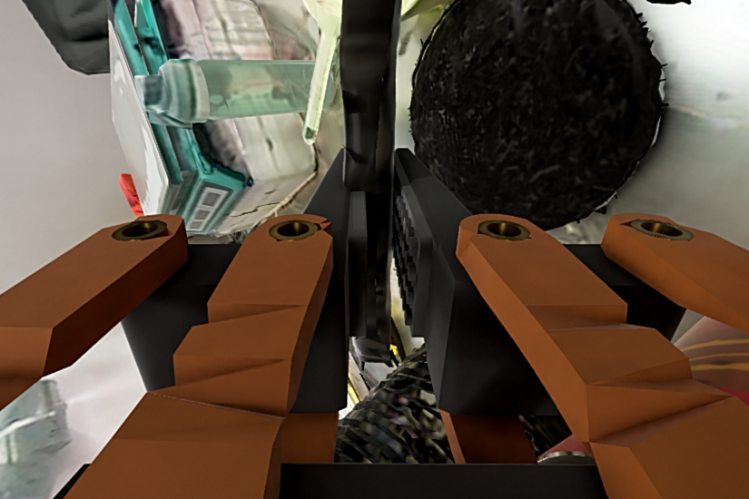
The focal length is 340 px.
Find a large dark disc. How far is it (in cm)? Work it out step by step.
Position in the image: (534, 70)
Endpoints: (425, 51), (656, 138)
Size in pixels = sqrt((656 - 425)**2 + (138 - 51)**2) = 247 px
Physical size ~ 20.0 cm
Depth = focal length * physical size / size in pixels = 340 * 20.0 / 247 = 27.5 cm
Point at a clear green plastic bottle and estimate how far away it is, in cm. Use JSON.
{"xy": [253, 77], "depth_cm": 41.5}
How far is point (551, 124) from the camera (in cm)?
26.3
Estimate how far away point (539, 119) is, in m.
0.267
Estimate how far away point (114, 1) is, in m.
0.424
